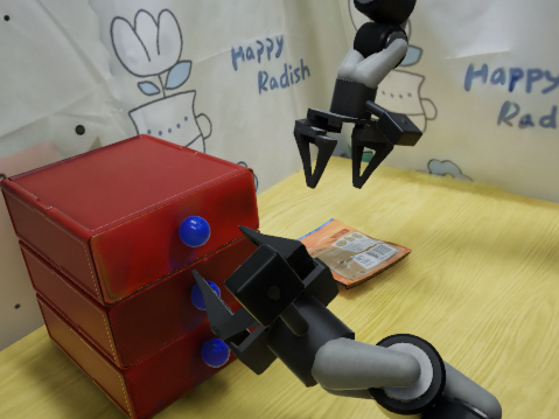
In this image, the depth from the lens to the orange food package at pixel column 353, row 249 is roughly 79.8 centimeters.
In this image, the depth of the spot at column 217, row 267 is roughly 59.2 centimeters.
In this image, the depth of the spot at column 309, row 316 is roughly 44.1 centimeters.
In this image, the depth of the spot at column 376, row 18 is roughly 71.1 centimeters.
